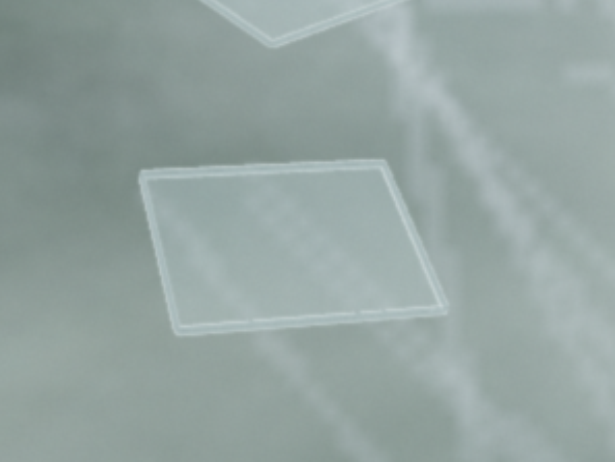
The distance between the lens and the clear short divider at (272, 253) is 28.2 cm.
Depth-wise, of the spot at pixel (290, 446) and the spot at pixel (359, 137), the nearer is the spot at pixel (290, 446).
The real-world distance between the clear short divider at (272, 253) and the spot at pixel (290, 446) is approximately 4.9 cm.
